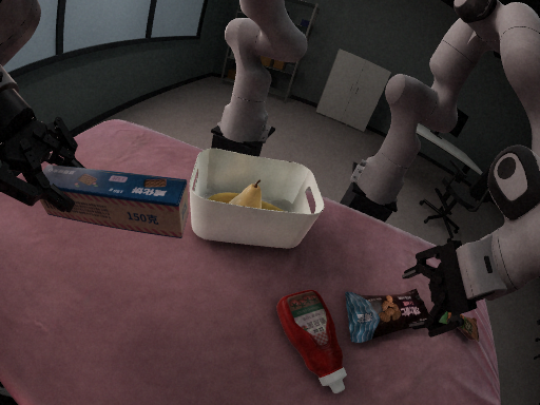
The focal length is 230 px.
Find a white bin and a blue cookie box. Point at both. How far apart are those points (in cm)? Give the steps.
White bin: pixel (282, 184), depth ≈ 52.4 cm
Blue cookie box: pixel (95, 203), depth ≈ 20.7 cm
Offset in the image plane ≈ 22.6 cm
Depth offset = 52.4 - 20.7 = 31.7 cm
Distance = sqrt(offset in the image plane^2 + depth offset^2) = sqrt(22.6^2 + 31.7^2) = 38.9 cm
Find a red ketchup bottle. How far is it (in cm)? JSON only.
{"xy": [304, 332], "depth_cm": 29.6}
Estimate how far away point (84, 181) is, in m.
0.205
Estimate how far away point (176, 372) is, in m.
0.237
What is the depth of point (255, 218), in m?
0.377
